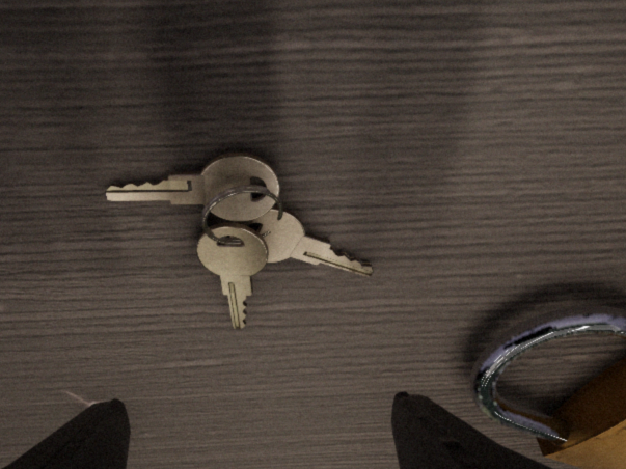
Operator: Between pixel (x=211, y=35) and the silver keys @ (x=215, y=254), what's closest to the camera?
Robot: pixel (x=211, y=35)
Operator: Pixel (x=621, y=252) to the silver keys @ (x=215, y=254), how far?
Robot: about 10.8 centimeters
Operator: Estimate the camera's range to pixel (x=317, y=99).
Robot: about 14.3 centimeters
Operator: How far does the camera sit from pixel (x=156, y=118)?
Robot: about 14.2 centimeters
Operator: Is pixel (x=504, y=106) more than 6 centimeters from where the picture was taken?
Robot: yep
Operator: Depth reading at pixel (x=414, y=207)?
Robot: about 16.5 centimeters
